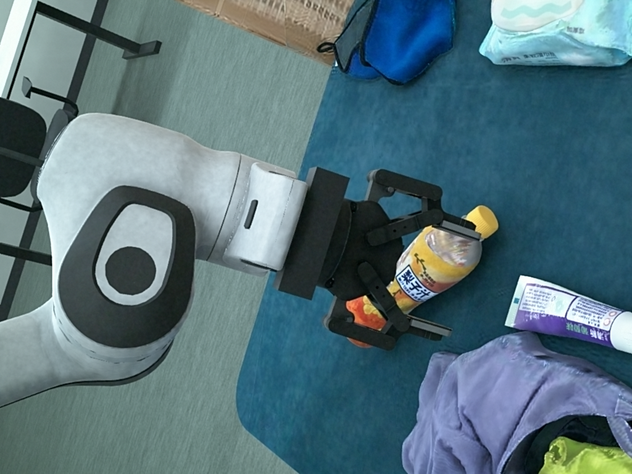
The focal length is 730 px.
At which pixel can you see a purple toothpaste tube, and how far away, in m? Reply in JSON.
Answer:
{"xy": [550, 315], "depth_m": 0.650}

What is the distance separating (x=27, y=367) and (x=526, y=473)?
41.7cm

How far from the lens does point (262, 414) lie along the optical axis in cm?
103.6

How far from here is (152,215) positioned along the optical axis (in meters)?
0.495

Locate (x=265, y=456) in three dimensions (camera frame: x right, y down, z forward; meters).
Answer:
(-0.158, 0.680, 2.271)

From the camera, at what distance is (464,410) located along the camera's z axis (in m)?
0.621

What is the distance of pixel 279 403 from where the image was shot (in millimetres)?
1009

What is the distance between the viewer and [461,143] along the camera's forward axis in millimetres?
842

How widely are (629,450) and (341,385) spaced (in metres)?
0.403

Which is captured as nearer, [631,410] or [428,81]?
[631,410]

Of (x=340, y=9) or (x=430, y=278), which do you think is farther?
(x=340, y=9)

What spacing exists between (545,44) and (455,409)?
35.9cm

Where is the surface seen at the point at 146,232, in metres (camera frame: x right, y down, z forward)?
(-0.113, -0.003, 0.488)

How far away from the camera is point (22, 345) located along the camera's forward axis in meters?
0.560

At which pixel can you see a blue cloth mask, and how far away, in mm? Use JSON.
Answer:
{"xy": [400, 44], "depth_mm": 935}

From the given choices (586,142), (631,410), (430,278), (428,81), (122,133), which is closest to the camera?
(122,133)

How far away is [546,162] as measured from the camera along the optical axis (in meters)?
0.731

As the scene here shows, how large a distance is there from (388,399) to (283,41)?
60.6 cm

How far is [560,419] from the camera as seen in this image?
62.0cm
